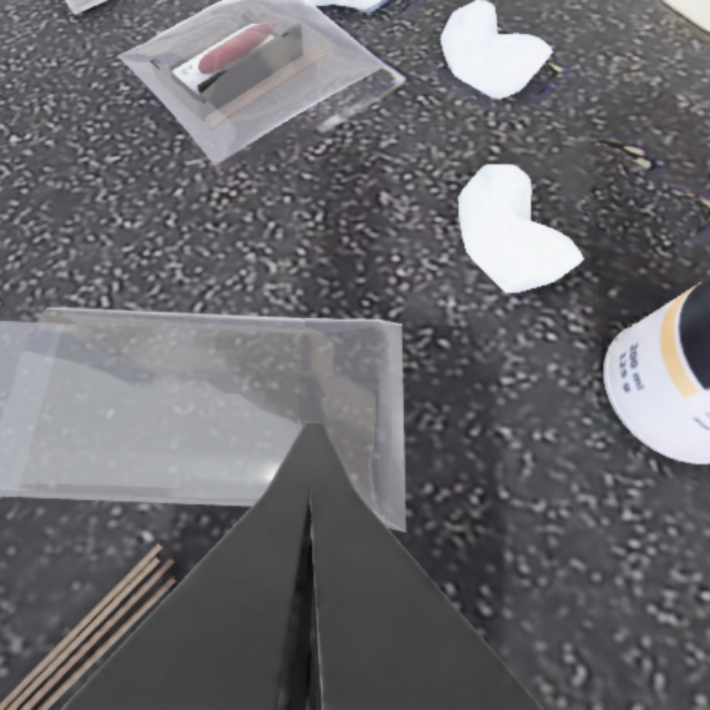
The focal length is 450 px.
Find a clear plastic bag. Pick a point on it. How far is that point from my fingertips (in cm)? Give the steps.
Where the fingertips would meet: at (313, 442), depth ≈ 10.9 cm
Clear plastic bag: at (36, 422), depth ≈ 13.1 cm
Ahead = object depth - fingertip depth = 13.1 - 10.9 = 2.2 cm
Right of the fingertips ≈ -8.1 cm
Down from the fingertips ≈ -0.2 cm
Distance = sqrt(ahead^2 + right^2 + down^2) = sqrt(2.2^2 + (-8.1)^2 + (-0.2)^2) = 8.4 cm
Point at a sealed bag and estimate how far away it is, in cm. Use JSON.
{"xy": [213, 89], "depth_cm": 19.2}
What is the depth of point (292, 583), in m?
0.05
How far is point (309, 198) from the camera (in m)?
0.19
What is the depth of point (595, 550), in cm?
14.5
